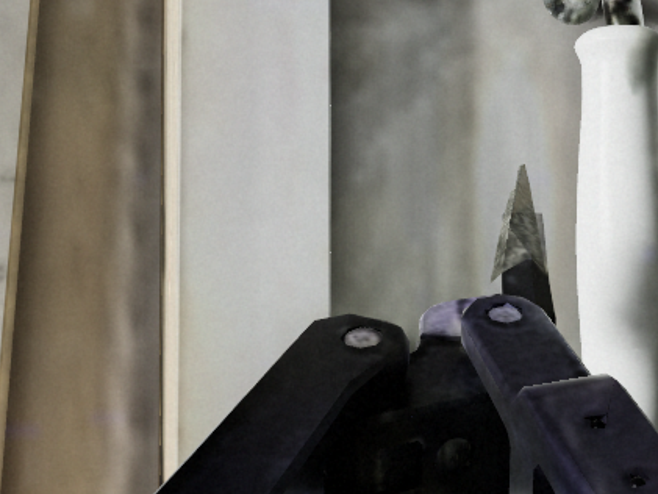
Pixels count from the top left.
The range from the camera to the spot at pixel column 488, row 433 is 11.7cm.
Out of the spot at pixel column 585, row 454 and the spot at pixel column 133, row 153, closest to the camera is the spot at pixel column 585, row 454.
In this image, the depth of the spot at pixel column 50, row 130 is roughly 35.3cm.
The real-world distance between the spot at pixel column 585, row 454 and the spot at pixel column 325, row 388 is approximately 3.2cm.
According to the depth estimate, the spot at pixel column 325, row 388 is 10.9cm from the camera.
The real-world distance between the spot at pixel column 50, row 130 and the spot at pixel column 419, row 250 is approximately 19.4cm.
